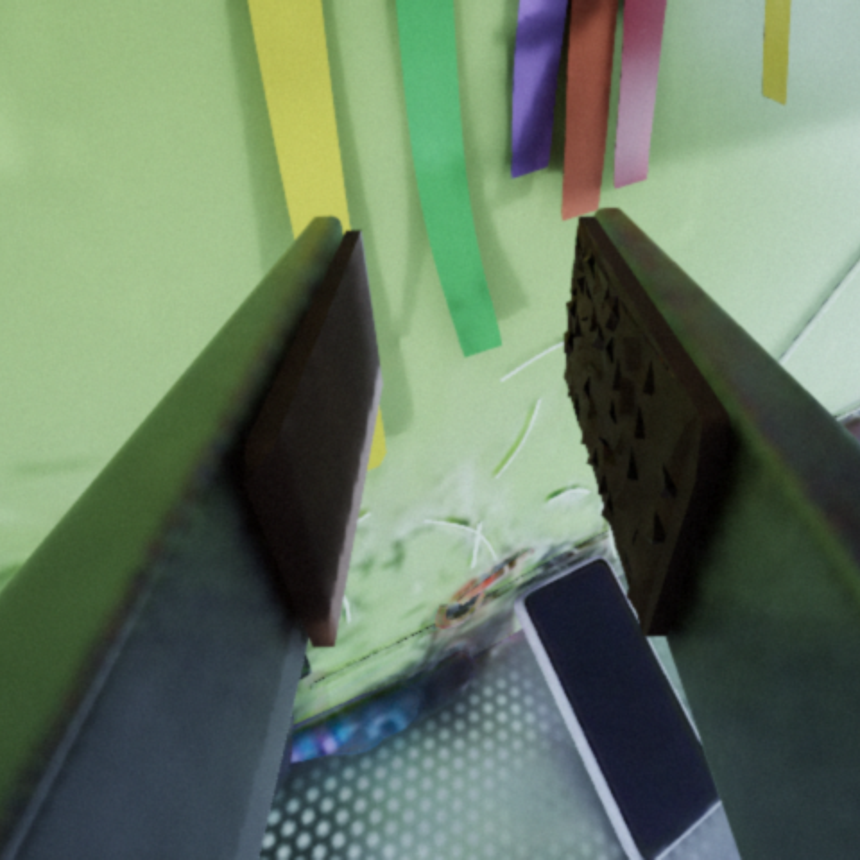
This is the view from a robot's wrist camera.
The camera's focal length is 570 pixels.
forward gap from the gripper tips along the gripper's pointing direction to the black phone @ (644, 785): 2.5 inches
the multicoloured woven mat @ (432, 126) distance (gripper tips): 3.0 inches
claw tip to the orange red scrap @ (481, 586) distance: 10.3 inches
end effector advance needed to reach the surface at (753, 20): 5.2 inches
fingertip plane to the surface at (627, 63): 3.8 inches
